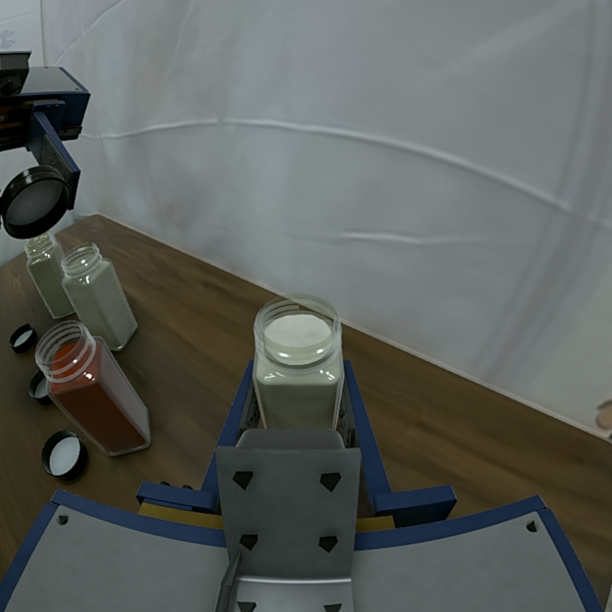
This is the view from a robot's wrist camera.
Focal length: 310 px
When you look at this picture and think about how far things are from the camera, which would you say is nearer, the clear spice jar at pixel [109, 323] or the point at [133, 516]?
The point at [133, 516]
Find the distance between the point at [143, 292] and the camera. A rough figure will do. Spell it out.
Thirteen inches
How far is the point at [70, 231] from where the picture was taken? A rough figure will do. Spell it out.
Twenty inches
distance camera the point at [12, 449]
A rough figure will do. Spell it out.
Six inches
